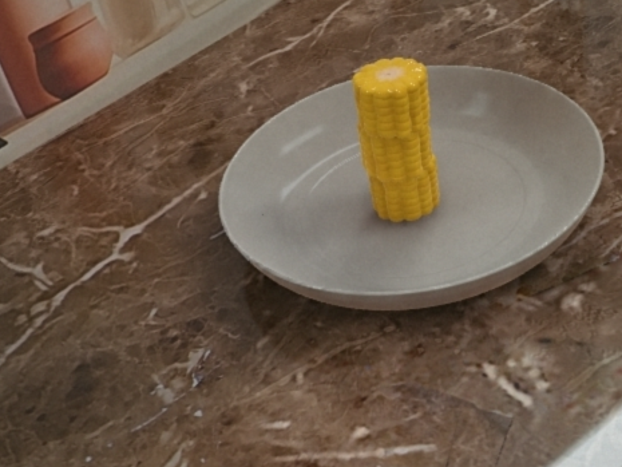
How far is point <529, 98> from the yellow corn chunk located at <415, 149> in centimetres? Reply in plain English. Answer: About 12.7 cm, straight-line.
Please report the distance between the lens and the light gray plate located at <516, 137>. [centimetres] Reply in plain English. Answer: 69.5 cm or so.
How far is the yellow corn chunk located at <415, 149> from where the picture was taken in centimetres? Reply in plain English. Answer: Estimated at 61.7 cm.
Range to point <83, 459> in centimetres? Reply in plain English. Answer: About 55.3 cm from the camera.
Tell me the distance from the viewpoint to point <543, 111>. [centimetres] Reply in plain English. Answer: It's roughly 68.7 cm from the lens.
Camera distance of point <320, 280> in centimetres? Reply in plain English. Answer: It's roughly 61.6 cm from the lens.
Measure point <320, 280> to the light gray plate located at <516, 137>, straight line. [centimetres] Reply in plain English. Answer: Around 18.6 cm.
